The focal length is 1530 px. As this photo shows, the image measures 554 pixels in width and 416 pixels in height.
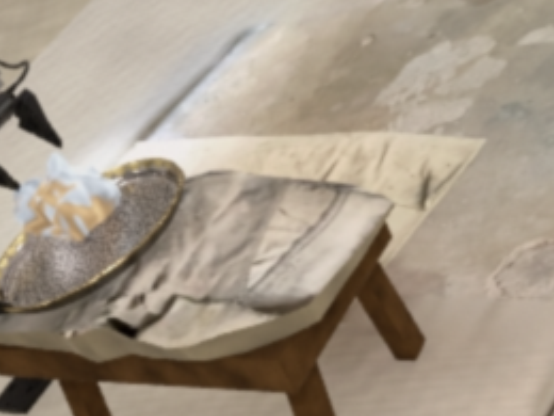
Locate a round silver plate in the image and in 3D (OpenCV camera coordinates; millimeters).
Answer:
[137,227], at (-187, 26, 2050)

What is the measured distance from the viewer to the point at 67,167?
7.065 feet

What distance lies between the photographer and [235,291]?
1856 millimetres

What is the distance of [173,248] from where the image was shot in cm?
197.1

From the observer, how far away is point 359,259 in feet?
6.14

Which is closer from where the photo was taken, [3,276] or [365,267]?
[365,267]

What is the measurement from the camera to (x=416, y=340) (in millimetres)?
2078

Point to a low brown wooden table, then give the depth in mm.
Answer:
[82,389], 2124 mm

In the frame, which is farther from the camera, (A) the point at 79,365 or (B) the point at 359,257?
(A) the point at 79,365

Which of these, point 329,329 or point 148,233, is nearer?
point 329,329

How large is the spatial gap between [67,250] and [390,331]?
0.46m

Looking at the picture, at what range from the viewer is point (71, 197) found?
6.874 ft

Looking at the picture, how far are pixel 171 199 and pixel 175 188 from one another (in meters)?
0.03

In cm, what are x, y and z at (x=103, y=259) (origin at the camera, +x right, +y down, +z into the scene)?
(-23.0, 6.8, 202.6)

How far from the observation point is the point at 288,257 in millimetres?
1877

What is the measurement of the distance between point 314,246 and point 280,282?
7.4cm

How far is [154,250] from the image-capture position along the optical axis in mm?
1978

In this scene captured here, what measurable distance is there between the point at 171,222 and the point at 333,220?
22.9 centimetres

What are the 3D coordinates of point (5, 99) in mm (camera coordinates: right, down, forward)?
(-361, -144, 2043)
